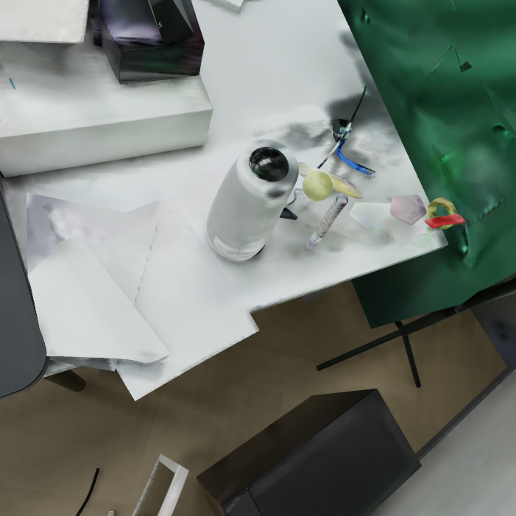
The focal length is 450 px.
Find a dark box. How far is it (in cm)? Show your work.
Pixel: (125, 14)
Endpoints: (92, 26), (195, 14)
Size in the image = sqrt((195 - 92)^2 + (26 - 14)^2) = 104 px
Physical size: about 15.2 cm
Depth = focal length * physical size / size in the image = 450 * 15.2 / 104 = 65.8 cm
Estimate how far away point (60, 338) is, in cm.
63.4
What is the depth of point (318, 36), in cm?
104.6
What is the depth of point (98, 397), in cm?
125.7
